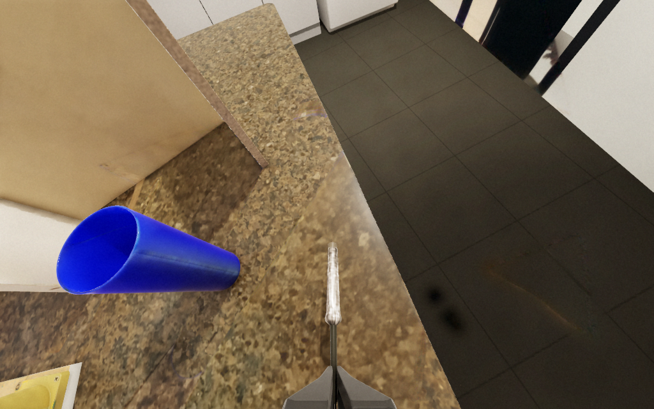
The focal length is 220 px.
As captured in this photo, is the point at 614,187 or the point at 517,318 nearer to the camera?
the point at 517,318

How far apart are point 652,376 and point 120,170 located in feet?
5.757

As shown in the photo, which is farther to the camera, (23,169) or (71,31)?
(23,169)

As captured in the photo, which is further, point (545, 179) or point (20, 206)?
point (545, 179)

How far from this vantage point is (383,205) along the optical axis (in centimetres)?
124.7

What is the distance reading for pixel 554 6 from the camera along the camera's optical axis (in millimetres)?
1132

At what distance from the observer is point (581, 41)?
1086mm

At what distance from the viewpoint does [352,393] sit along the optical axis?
0.103 meters

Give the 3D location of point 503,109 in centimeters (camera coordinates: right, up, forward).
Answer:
(108.9, 58.5, 136.0)

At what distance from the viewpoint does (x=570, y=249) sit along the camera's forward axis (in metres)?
1.016

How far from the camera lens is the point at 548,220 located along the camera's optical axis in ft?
3.537

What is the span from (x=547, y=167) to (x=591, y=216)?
29.6 centimetres

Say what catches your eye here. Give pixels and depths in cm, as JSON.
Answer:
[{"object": "screwdriver", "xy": [332, 314], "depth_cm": 17.6}, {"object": "blue cup", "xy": [91, 261], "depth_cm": 18.0}]

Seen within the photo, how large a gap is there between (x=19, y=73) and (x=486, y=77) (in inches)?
78.62

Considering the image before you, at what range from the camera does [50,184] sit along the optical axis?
31.6 cm

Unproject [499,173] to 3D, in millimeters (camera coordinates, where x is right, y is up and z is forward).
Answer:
(947, 170, 1209)

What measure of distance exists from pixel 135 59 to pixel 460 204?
1326 mm

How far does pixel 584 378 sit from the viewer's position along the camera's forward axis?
84.5cm
